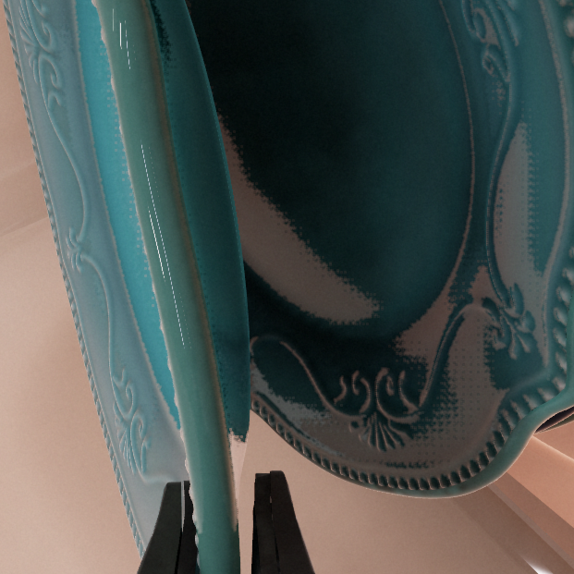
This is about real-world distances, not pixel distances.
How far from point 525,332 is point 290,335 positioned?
10.5cm

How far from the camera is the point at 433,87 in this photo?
0.173 meters

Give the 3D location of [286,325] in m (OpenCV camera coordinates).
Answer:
(0.000, 0.012, 0.256)

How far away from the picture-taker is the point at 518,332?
16.2cm

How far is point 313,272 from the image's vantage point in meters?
0.237

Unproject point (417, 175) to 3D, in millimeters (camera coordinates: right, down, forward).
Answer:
(29, -25, 187)

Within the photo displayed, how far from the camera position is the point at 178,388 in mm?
91

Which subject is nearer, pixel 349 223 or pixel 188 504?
pixel 188 504

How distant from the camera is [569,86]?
0.425 feet

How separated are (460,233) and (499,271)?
0.063 feet

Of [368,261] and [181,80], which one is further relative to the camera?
[368,261]

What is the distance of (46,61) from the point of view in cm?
24.4

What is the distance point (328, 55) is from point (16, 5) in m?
0.107

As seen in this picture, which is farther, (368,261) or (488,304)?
(368,261)

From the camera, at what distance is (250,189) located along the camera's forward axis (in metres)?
0.247

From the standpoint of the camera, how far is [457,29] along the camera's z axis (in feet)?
0.520

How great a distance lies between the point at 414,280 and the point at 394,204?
0.77 inches
